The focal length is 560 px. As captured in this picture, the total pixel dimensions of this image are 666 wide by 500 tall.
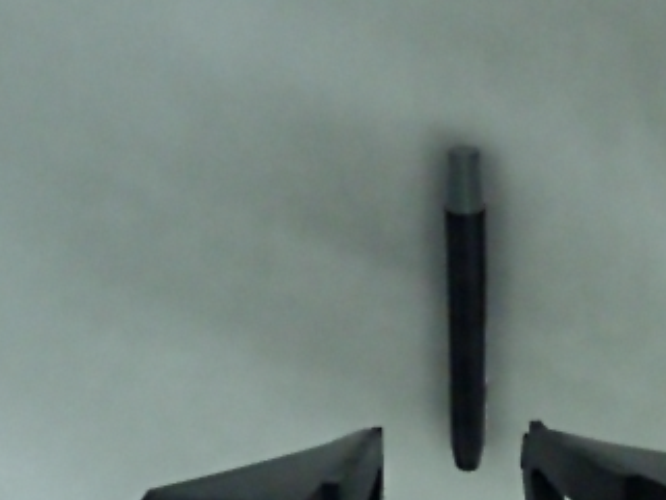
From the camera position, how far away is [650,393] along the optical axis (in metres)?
0.19

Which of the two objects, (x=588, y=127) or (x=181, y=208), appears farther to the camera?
(x=181, y=208)

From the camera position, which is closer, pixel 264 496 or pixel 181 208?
pixel 264 496

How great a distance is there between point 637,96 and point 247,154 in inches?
4.72

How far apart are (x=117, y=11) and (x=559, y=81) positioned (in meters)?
0.14

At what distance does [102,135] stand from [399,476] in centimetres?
17.5

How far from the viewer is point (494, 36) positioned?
0.474 feet

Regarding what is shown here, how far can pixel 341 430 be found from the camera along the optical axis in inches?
8.39

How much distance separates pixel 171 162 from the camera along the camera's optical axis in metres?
0.18

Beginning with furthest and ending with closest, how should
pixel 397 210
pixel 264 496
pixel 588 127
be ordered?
pixel 397 210 > pixel 588 127 > pixel 264 496

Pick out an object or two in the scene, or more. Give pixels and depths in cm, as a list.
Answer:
- black pen [472,270]: 16.0 cm

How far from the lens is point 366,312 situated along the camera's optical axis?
7.41 inches

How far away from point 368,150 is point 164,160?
0.07 m

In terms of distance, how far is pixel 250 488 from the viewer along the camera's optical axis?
6.8 centimetres

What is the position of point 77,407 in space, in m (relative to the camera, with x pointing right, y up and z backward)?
(-0.119, -0.070, -0.233)

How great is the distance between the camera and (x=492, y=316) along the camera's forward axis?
182mm

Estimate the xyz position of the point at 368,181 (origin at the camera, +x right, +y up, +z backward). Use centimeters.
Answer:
(1.1, 2.1, -16.9)

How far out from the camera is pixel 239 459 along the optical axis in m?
0.23
